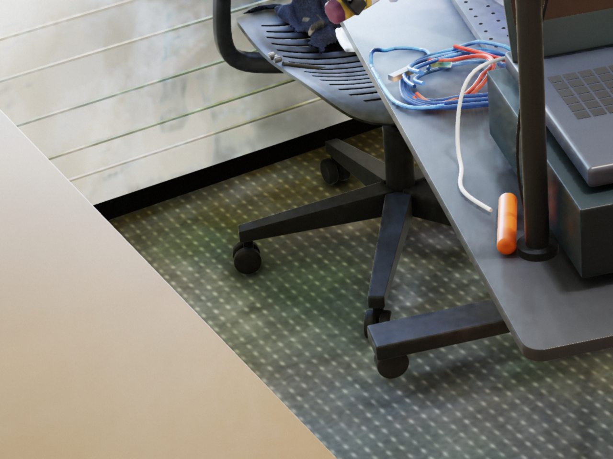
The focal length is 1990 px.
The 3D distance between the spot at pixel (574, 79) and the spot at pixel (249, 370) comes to two feet.
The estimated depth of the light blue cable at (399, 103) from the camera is nine feet.
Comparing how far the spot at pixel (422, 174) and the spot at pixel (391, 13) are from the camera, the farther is the spot at pixel (422, 174).
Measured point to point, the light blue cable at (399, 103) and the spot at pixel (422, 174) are three feet apart.
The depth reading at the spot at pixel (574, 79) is eight feet.
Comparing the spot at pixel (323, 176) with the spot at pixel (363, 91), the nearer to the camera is the spot at pixel (363, 91).
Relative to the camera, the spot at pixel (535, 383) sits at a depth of ten feet.
